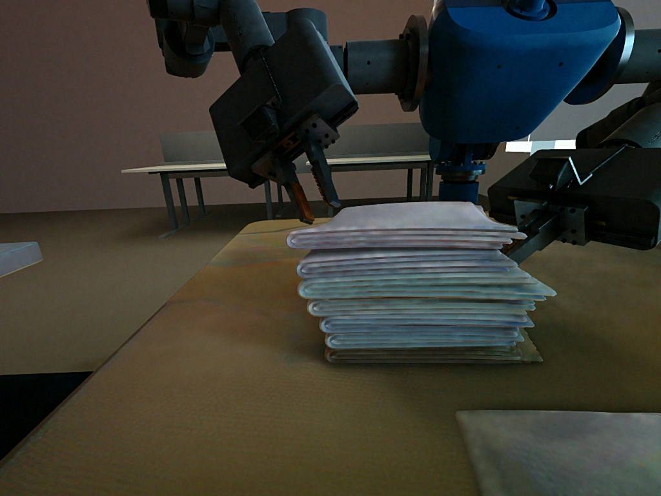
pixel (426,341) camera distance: 21 cm
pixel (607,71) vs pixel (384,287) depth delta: 39 cm
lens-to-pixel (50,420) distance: 18 cm
